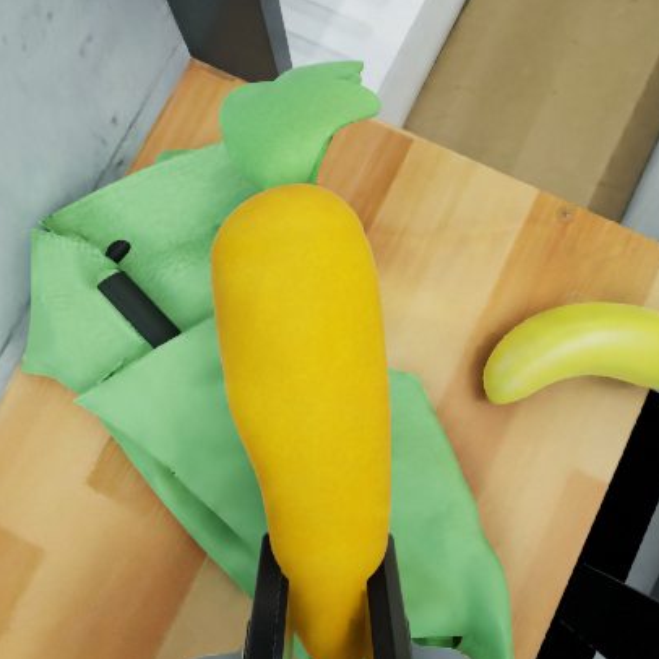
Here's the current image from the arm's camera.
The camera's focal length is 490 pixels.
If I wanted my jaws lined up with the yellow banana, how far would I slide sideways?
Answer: Probably 9.2 cm right.
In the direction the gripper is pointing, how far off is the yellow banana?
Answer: Looks like 8.3 cm.
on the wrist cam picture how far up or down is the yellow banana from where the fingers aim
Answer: Should be 2.0 cm up.
